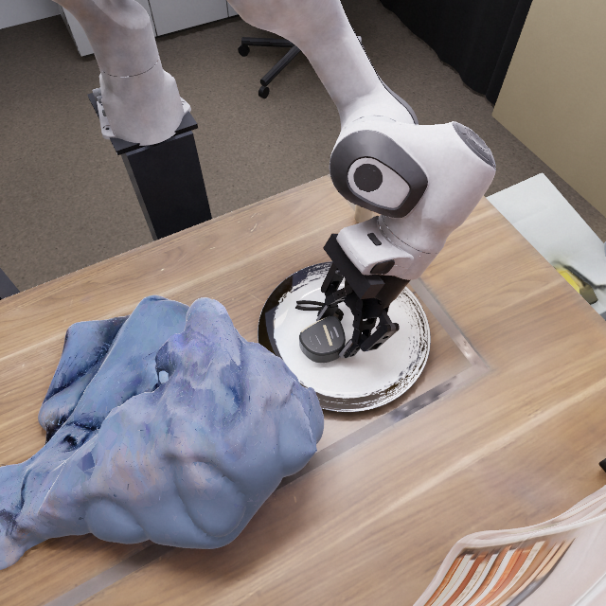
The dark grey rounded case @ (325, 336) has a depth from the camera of 76.6 cm.
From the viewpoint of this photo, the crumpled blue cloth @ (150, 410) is 58.2 cm away.
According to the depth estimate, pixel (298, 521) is 66.0 cm from the camera.
